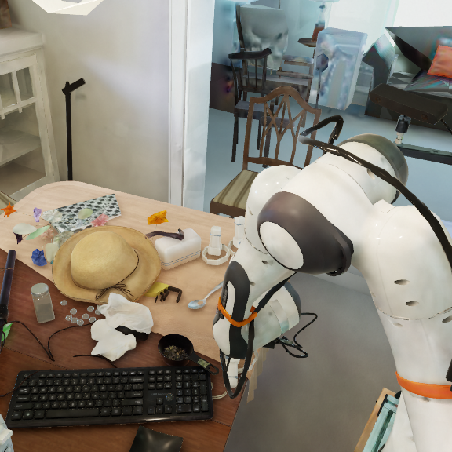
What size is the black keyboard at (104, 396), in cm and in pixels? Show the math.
Real span ≈ 45.0 cm
Edge pixels: (11, 399), (211, 393)
Apparent span = √((211 − 11)² + (399 − 393)²) = 200 px
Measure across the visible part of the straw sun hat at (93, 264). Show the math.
Real span ≈ 32.4 cm
Edge pixels: (52, 264), (161, 264)
Apparent span = 161 − 52 = 109 px
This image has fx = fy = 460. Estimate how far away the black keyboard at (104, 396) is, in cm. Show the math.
Distance from the camera = focal length × real span / apparent span = 460 × 45.0 / 200 = 103.5 cm
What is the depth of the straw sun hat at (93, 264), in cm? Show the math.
Distance from the camera = focal length × real span / apparent span = 460 × 32.4 / 109 = 136.7 cm
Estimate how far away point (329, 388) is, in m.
2.044
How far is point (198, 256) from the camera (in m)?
1.501
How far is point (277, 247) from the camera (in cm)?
53.0
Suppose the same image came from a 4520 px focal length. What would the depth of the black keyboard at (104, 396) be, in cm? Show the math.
Distance from the camera = focal length × real span / apparent span = 4520 × 45.0 / 200 = 1017.0 cm
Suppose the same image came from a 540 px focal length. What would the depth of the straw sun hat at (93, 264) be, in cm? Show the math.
Distance from the camera = focal length × real span / apparent span = 540 × 32.4 / 109 = 160.5 cm
